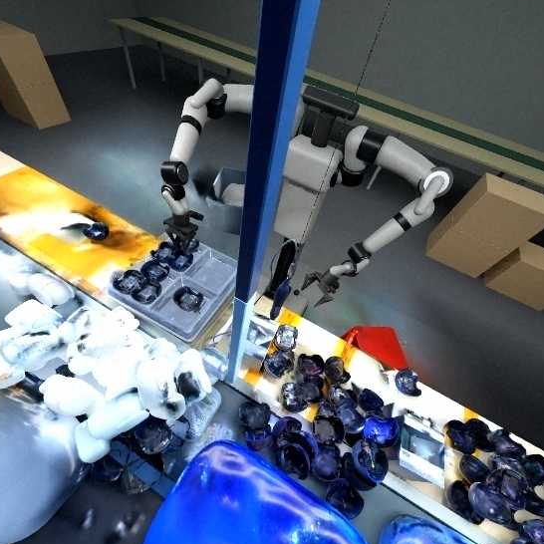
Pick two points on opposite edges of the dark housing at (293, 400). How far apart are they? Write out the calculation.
True size ≈ 10.6 cm
Endpoints: (287, 382), (297, 413)
Apparent size = √((297 - 287)² + (413 - 382)²) = 33 px
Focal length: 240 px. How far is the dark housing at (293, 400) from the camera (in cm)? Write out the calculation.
Distance from the camera = focal length × true size / apparent size = 240 × 10.6 / 33 = 77.1 cm
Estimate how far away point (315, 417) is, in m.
0.754
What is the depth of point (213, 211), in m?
2.179
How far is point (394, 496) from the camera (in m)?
0.726
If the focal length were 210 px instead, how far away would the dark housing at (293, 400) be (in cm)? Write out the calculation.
Distance from the camera = focal length × true size / apparent size = 210 × 10.6 / 33 = 67.5 cm
